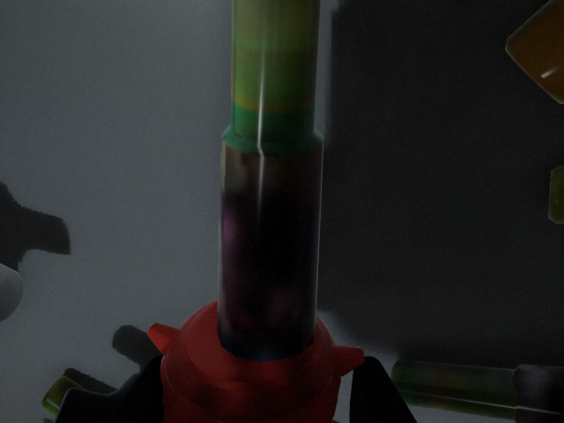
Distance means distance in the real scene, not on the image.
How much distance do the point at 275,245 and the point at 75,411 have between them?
0.256 feet

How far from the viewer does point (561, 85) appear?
67 mm

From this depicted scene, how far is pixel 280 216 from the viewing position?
0.070 metres

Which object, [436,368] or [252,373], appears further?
[436,368]

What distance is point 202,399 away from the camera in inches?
3.04

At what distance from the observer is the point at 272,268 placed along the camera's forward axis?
0.073 meters

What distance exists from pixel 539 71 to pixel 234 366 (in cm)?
4.9

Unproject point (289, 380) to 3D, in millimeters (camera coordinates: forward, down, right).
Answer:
(78, 21, 1)

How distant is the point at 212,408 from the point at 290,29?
0.147 feet

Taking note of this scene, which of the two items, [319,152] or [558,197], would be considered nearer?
[319,152]

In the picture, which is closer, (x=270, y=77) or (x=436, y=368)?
(x=270, y=77)

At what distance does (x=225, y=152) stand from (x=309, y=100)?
0.036ft

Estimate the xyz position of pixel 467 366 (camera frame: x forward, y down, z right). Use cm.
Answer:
(12.2, 3.0, 3.6)

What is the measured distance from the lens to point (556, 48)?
6.6 cm

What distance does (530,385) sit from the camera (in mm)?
113

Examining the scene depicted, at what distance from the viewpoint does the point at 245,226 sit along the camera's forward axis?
0.232 feet

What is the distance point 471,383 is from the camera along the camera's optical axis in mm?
118
